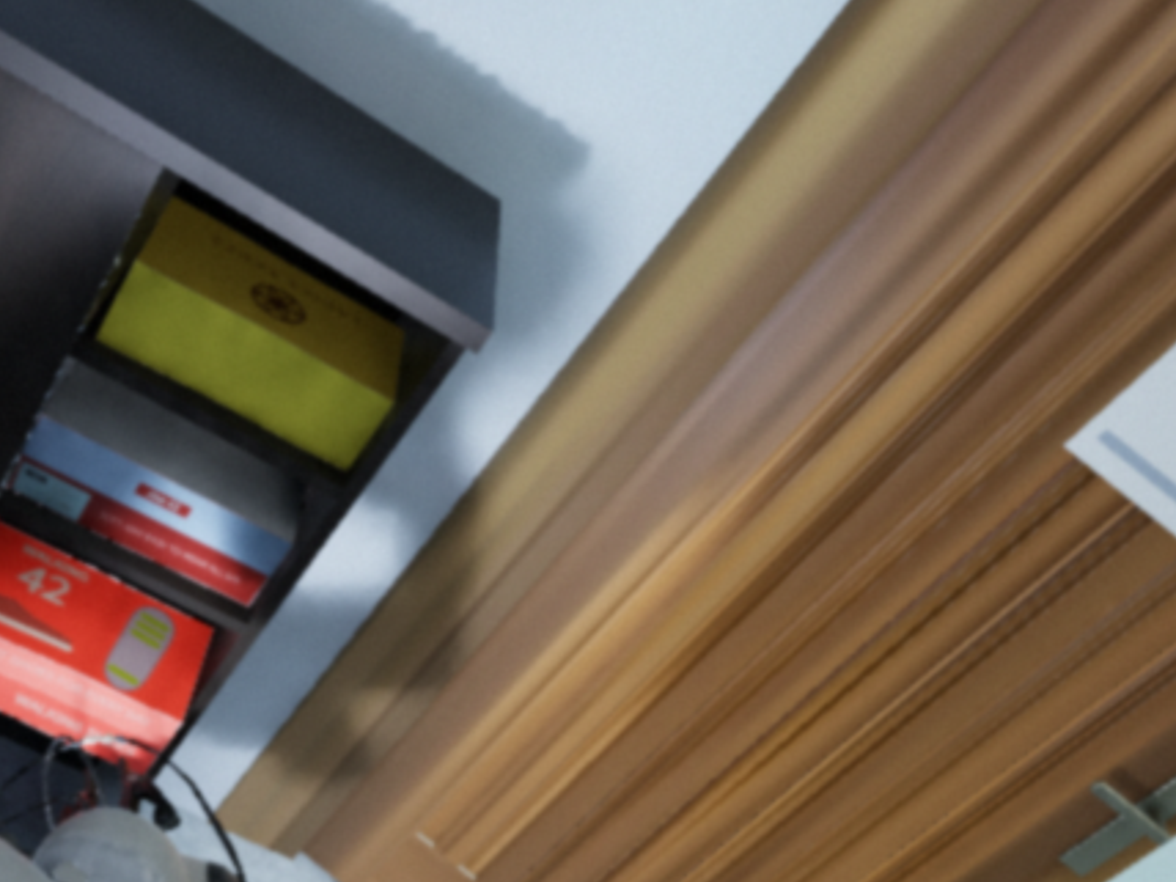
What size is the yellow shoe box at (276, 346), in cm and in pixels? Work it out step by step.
True size ≈ 28.5 cm
Edges: (132, 266), (390, 409)
Apparent size = sqrt((390 - 132)^2 + (409 - 266)^2) = 295 px
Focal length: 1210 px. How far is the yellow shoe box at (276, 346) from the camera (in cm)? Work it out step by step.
Distance from the camera = focal length * true size / apparent size = 1210 * 28.5 / 295 = 116.9 cm
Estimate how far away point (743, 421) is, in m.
1.569
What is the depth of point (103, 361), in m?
1.192
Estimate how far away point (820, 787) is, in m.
1.760
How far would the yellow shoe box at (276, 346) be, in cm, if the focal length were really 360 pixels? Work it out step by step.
Distance from the camera = focal length * true size / apparent size = 360 * 28.5 / 295 = 34.8 cm
